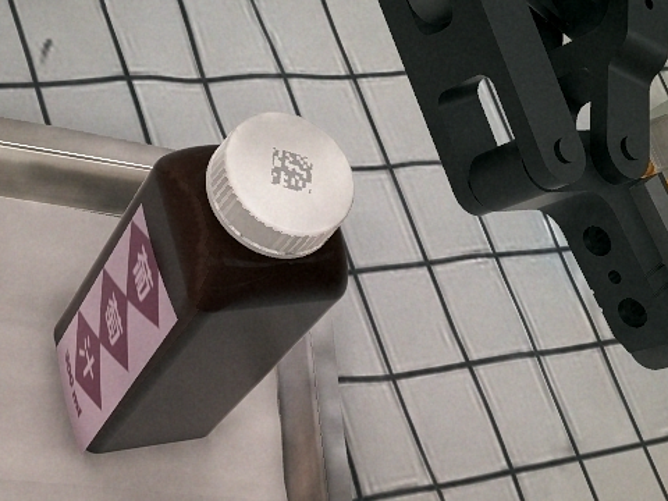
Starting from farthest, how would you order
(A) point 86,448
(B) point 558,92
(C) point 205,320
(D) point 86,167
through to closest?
(D) point 86,167 → (A) point 86,448 → (C) point 205,320 → (B) point 558,92

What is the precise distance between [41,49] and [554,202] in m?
0.341

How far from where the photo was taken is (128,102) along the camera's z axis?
1.912ft

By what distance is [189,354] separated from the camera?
432 mm

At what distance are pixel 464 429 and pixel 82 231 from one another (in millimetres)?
174

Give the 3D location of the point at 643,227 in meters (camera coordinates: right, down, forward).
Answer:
(0.061, -0.005, 0.284)

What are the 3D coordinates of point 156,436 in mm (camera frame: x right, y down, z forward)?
(-62, 65, 500)

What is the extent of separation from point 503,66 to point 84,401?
26.6 centimetres

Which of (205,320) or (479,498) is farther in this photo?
(479,498)

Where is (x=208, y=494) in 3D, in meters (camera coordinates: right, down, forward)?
(-0.045, 0.087, 0.514)

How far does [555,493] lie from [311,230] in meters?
0.245

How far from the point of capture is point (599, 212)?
0.924ft

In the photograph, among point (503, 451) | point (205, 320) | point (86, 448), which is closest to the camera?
point (205, 320)

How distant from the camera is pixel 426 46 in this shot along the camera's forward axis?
275 mm

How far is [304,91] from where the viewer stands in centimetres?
63.0

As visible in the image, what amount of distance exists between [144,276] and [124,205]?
12.7cm

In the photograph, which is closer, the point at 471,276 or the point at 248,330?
the point at 248,330

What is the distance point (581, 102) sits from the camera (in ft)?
0.986

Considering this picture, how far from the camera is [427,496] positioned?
0.563m

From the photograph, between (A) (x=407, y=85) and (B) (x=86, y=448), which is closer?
(B) (x=86, y=448)

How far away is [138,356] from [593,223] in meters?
0.196

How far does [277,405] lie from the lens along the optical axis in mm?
547

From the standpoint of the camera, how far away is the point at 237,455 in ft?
1.730
